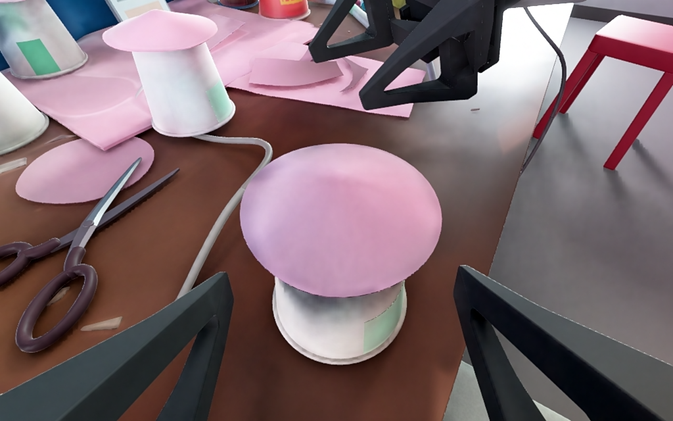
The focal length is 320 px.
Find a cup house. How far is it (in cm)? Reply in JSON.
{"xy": [355, 239], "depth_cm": 10.1}
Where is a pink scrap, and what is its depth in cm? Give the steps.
Position in the image: (287, 72)
Edge pixels: (251, 71), (343, 74)
Size in the image = √((343 − 251)² + (74 − 71)²) = 92 px
True size ≈ 9.6 cm
Distance from the camera = focal length × true size ÷ size in the image = 320 × 9.6 ÷ 92 = 33.4 cm
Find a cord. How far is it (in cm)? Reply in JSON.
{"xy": [551, 43], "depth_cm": 37.6}
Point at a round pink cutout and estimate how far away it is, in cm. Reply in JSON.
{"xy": [51, 182], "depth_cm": 23.2}
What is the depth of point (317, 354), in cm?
14.9
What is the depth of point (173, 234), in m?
0.203
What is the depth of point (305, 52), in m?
0.370
